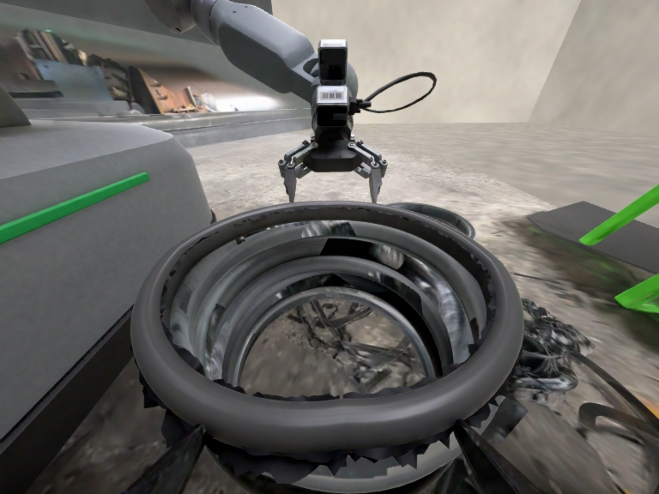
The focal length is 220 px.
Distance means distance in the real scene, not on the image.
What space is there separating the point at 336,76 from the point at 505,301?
361 mm

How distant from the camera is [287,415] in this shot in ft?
0.273

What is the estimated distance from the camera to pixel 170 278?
0.516ft

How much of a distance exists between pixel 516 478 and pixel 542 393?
0.898 ft

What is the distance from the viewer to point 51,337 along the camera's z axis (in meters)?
0.174

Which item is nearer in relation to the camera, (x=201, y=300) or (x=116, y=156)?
(x=201, y=300)

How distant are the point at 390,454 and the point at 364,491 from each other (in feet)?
0.111

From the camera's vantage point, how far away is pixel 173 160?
1.029 feet

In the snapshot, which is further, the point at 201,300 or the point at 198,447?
the point at 201,300

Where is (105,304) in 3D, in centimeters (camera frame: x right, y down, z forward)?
(-22.4, 5.7, 21.5)

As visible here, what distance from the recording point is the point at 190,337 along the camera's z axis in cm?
15.8

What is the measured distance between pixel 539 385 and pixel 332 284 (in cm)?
27.9

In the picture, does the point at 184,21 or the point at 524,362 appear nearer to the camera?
the point at 524,362

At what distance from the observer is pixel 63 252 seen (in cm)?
18.2

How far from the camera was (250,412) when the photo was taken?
3.31 inches

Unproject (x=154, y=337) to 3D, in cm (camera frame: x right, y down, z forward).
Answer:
(-9.0, 4.7, 11.1)

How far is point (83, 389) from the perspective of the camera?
7.58 inches

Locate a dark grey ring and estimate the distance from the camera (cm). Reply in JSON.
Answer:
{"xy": [339, 432], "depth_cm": 8.1}
